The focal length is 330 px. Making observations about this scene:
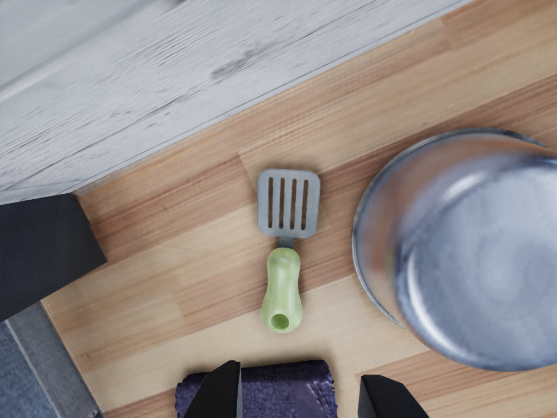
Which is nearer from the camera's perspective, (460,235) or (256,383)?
(460,235)

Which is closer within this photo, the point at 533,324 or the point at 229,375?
the point at 229,375

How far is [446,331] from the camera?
138mm

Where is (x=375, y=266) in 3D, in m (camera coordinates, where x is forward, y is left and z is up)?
(0.156, -0.047, -0.027)

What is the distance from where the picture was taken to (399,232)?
0.138 meters

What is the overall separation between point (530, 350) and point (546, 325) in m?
0.013

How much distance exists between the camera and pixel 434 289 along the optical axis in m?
0.135

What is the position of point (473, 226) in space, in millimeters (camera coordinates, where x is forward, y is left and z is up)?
(129, -77, -7)

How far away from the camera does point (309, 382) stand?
0.182m

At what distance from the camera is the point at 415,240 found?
133 millimetres

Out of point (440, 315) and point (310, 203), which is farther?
point (310, 203)

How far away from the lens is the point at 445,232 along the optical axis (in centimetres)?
13.0

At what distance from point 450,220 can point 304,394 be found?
12.6cm

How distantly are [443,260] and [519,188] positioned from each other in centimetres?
3.9

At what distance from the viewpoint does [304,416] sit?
0.618 ft

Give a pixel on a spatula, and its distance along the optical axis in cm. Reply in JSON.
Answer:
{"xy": [282, 277], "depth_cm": 17.3}

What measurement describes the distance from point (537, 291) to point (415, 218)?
0.056 metres

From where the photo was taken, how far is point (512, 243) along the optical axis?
12.9 centimetres
